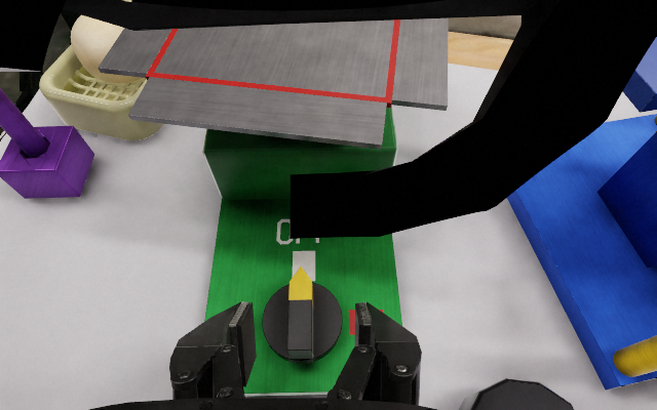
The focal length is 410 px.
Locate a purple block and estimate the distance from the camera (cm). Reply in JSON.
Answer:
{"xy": [36, 178], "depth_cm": 26.9}

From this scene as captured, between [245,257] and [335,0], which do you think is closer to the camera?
[335,0]

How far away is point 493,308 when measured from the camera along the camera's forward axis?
248mm

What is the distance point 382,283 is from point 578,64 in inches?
9.25

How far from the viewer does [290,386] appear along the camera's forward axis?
0.707 feet

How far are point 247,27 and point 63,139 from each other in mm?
161

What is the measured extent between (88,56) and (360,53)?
0.216m

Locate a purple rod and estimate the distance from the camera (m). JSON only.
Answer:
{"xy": [29, 136], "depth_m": 0.261}

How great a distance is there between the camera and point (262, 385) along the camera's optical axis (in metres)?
0.216

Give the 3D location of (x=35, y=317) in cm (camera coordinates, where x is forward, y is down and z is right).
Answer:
(24.6, 6.7, -17.5)

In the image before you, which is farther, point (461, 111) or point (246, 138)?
point (461, 111)

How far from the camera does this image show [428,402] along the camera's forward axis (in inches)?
8.70

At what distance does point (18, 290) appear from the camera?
0.835 feet

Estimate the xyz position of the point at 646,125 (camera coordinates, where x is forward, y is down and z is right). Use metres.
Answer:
(0.306, -0.059, 0.236)

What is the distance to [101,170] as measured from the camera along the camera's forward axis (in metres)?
0.303

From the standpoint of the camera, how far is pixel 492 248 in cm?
26.9

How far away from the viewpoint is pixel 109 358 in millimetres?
233

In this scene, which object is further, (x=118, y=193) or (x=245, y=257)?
(x=118, y=193)

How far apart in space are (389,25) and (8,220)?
278 millimetres
